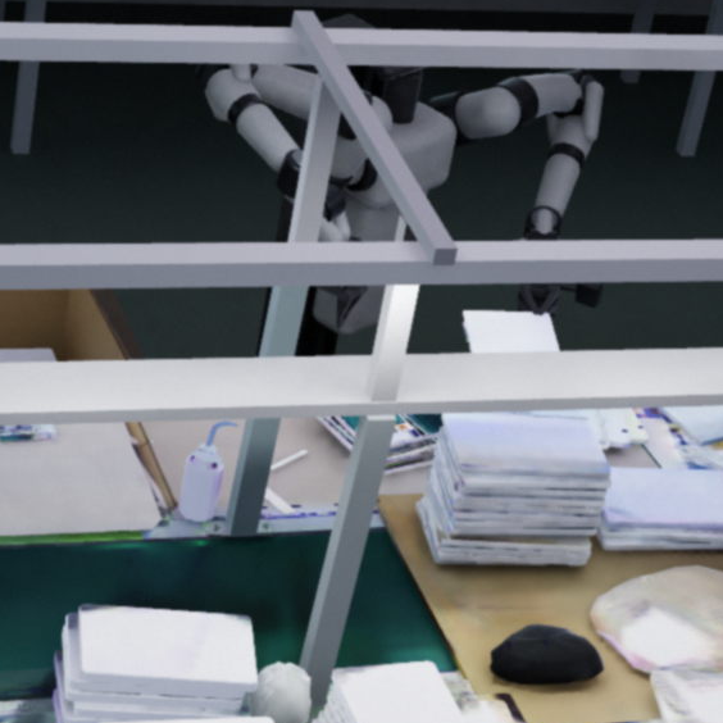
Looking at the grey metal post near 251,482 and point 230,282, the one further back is the grey metal post near 251,482.
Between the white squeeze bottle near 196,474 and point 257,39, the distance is 2.3 feet.
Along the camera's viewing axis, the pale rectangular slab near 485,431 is 14.6 feet out.
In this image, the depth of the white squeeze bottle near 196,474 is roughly 14.4 feet.
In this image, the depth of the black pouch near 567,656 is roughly 13.8 feet.
